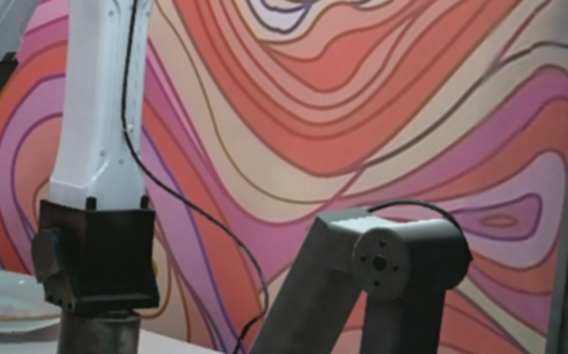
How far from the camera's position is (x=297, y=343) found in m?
2.018

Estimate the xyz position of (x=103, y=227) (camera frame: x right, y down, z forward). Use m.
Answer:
(-0.138, 0.039, 2.936)

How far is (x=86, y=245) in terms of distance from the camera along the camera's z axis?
9.604 feet

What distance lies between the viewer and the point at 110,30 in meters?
2.920

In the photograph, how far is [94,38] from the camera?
2.926 meters

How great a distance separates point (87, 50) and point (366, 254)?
0.986m

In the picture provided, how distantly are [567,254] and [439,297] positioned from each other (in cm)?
103.2

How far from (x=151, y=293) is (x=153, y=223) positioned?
54 millimetres

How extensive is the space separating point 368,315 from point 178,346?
48.66 inches

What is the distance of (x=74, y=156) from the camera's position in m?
2.944

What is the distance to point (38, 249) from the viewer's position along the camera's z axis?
294.6cm

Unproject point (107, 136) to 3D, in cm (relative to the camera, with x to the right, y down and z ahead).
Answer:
(-13.5, -3.1, 293.3)

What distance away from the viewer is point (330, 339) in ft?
6.698

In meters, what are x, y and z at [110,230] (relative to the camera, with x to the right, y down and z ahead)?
(-0.133, 0.041, 2.940)

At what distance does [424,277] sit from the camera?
197.1 cm

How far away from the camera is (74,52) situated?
294.6 centimetres

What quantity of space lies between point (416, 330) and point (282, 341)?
7.8 cm

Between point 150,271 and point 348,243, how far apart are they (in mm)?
998
